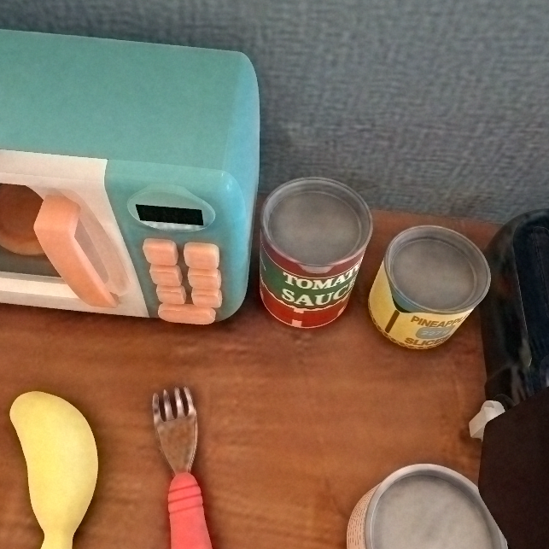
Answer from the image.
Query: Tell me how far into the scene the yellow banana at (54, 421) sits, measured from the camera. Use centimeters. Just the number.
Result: 27.7
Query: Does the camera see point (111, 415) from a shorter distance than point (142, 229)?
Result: No.
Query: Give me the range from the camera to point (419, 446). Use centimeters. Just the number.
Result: 30.3
